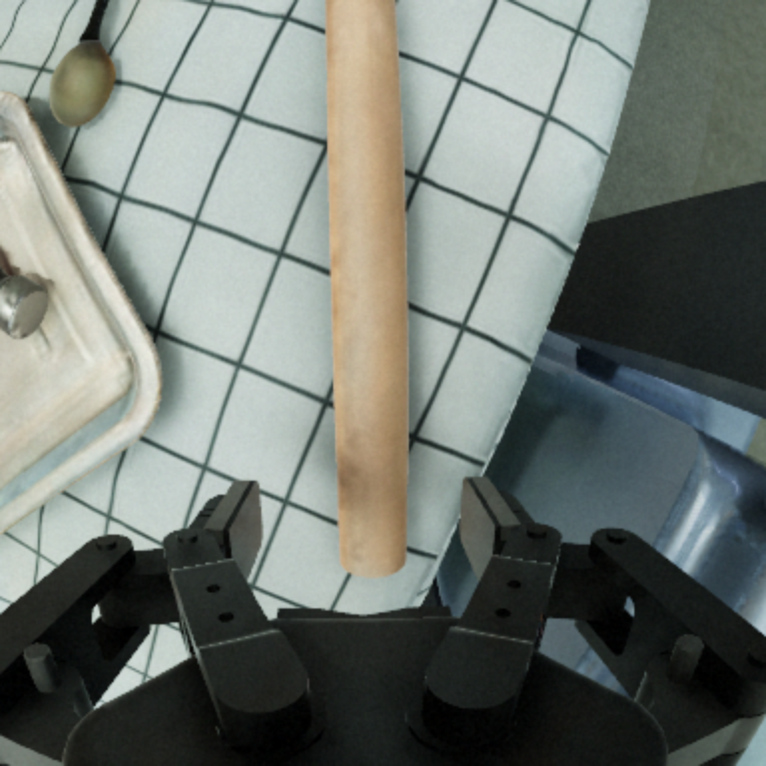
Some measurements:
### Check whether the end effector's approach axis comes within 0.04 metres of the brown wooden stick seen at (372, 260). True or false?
false

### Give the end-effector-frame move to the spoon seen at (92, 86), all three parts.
left 0.112 metres, up 0.158 metres, forward 0.044 metres

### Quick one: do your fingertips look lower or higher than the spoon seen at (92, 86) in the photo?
lower

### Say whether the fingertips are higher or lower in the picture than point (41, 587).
higher

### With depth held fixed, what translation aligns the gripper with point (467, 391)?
right 0.042 metres, up 0.027 metres

